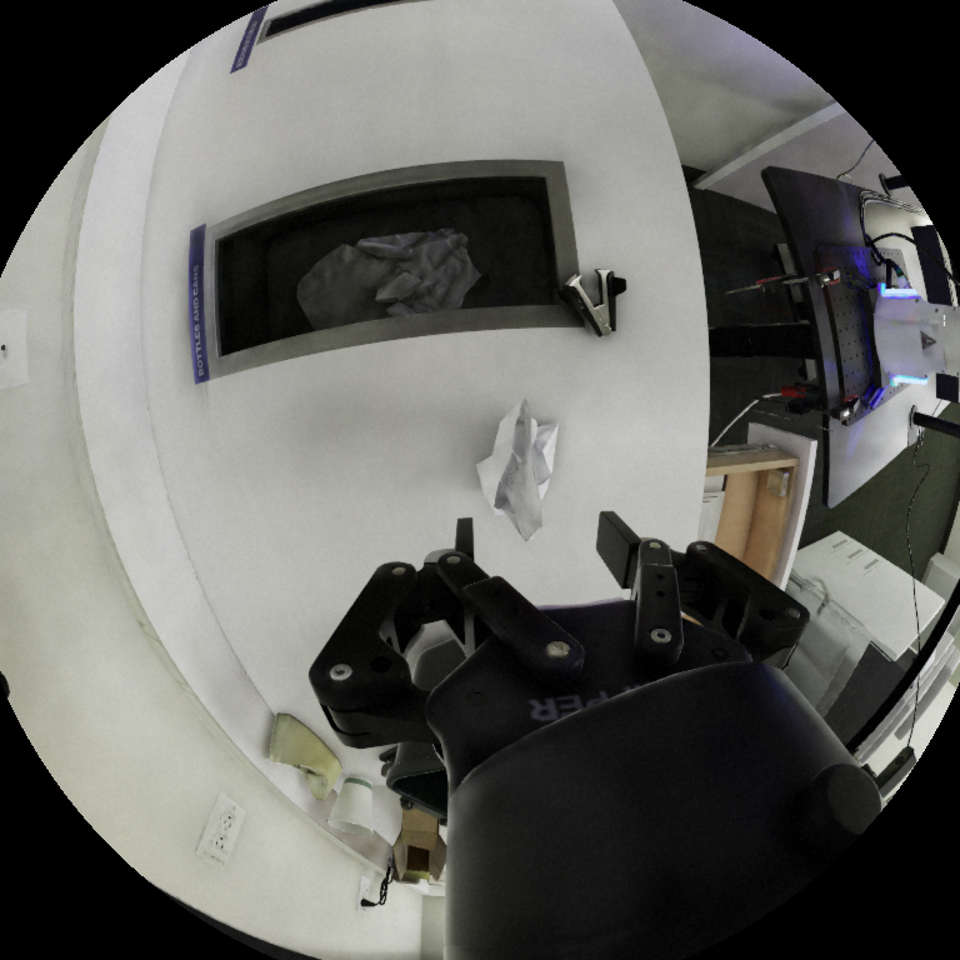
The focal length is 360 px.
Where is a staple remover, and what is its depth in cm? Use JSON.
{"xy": [598, 318], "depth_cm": 26.0}
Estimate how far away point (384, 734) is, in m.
0.07
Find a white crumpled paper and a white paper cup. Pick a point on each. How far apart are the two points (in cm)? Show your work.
White crumpled paper: at (525, 476), depth: about 24.9 cm
White paper cup: at (358, 806), depth: about 40.7 cm
Offset in the image plane: about 61.0 cm
Depth offset = 40.7 - 24.9 = 15.8 cm
Total distance = sqrt(offset in the image plane^2 + depth offset^2) = sqrt(61.0^2 + 15.8^2) = 63.0 cm
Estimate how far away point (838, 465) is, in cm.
40.9
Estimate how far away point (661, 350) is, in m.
0.28
